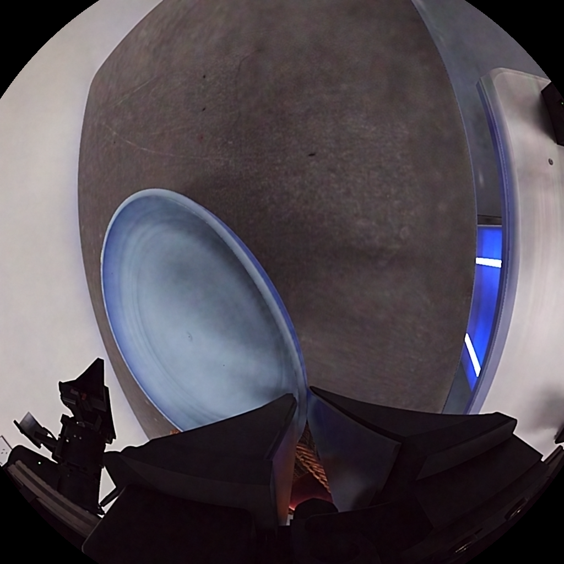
Prompt: What's the distance between the blue plate at <211, 316> and the surface at <60, 368>?
[A] 660 millimeters
[B] 112 millimeters
[C] 365 millimeters
[D] 202 millimeters
Response: A

Prompt: What's the distance between the surface at <324, 498> and the surface at <379, 322>?
[A] 139 millimeters
[B] 210 millimeters
[C] 92 millimeters
Response: B

Prompt: What's the distance between the surface at <118, 223> and the surface at <340, 64>?
[A] 406 millimeters
[B] 749 millimeters
[C] 1383 millimeters
[D] 220 millimeters
Response: D

Prompt: What's the distance between the surface at <186, 232> and the surface at <397, 394>?
[A] 390 millimeters
[B] 220 millimeters
Response: B

